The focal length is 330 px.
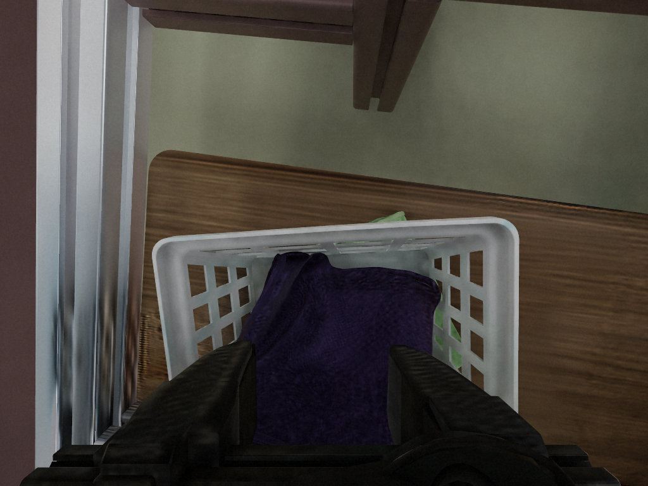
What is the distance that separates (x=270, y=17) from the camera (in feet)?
0.57

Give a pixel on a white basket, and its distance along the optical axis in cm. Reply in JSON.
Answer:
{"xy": [170, 290], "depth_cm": 15.0}

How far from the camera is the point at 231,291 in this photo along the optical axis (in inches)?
7.25

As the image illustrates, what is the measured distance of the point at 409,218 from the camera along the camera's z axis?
0.664ft

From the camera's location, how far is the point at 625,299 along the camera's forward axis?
0.647 feet

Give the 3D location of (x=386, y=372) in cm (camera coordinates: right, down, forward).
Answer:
(3.0, 6.2, 15.8)

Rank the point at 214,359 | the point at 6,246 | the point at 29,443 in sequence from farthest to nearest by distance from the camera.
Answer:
the point at 29,443, the point at 6,246, the point at 214,359

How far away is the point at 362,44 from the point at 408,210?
0.10m

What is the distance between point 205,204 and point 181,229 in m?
0.02

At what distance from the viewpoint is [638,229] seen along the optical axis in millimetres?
192

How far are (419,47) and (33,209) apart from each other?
41.8 cm

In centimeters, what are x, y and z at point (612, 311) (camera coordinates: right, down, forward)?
(17.3, 4.1, 19.9)

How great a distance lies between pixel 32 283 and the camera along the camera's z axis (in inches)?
14.70

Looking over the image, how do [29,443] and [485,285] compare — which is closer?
[485,285]

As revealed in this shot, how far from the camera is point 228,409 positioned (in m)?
0.06

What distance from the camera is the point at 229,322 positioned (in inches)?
7.14

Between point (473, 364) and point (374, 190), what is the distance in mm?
108

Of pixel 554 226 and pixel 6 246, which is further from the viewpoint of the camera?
pixel 6 246
